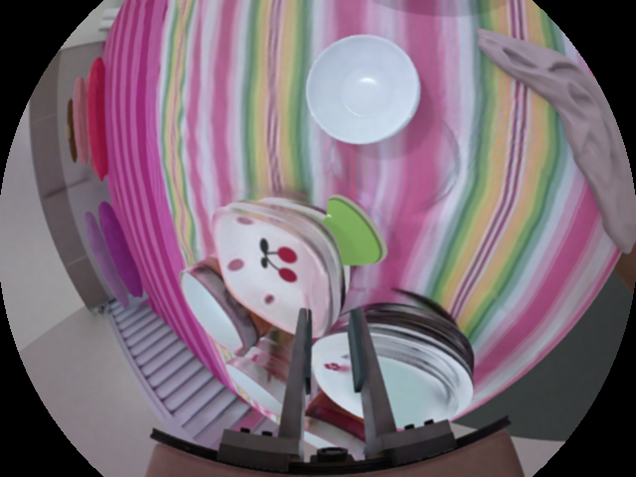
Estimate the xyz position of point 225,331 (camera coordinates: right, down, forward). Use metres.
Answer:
(-0.139, 0.139, 0.290)

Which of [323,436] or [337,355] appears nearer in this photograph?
[337,355]

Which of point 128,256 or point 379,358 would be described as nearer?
point 379,358

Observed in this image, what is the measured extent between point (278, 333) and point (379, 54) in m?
0.33

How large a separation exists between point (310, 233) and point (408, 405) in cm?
22.2

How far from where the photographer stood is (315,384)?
10.14 inches

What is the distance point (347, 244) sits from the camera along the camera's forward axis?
0.16m

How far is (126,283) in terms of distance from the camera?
105.1cm

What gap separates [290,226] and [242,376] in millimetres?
308

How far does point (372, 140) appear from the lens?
12.7 cm

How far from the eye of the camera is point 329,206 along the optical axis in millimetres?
157

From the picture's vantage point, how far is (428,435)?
0.05 m

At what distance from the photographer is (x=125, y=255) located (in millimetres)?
986

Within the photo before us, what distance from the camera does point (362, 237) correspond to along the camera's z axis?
0.500ft

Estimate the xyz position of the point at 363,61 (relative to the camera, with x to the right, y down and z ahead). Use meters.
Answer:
(0.031, -0.123, 0.117)

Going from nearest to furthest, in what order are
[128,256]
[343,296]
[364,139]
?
[364,139]
[343,296]
[128,256]

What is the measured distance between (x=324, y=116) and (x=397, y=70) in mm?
62

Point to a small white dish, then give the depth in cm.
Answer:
[357, 109], 13.8 cm

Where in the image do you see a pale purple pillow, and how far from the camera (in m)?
(119, 295), 1.037 m
